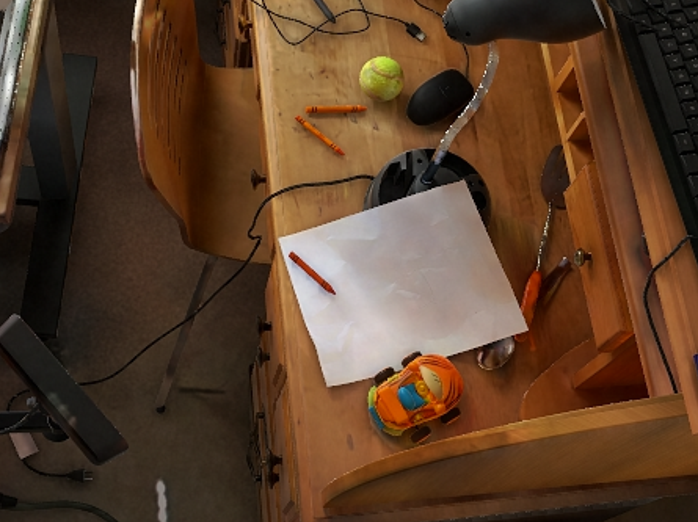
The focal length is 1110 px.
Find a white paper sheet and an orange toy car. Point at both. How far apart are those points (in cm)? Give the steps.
White paper sheet: at (402, 286), depth ≈ 145.7 cm
Orange toy car: at (421, 375), depth ≈ 137.8 cm
Gap in the image plane ≈ 10.6 cm
Depth gap = 145.7 - 137.8 = 7.9 cm
Distance = √(gap in the image plane² + depth gap²) = √(10.6² + 7.9²) = 13.2 cm
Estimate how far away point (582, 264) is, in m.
1.307
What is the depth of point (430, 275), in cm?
144.4
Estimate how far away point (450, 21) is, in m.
1.144
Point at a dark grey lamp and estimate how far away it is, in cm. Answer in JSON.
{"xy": [537, 3], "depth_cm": 108.5}
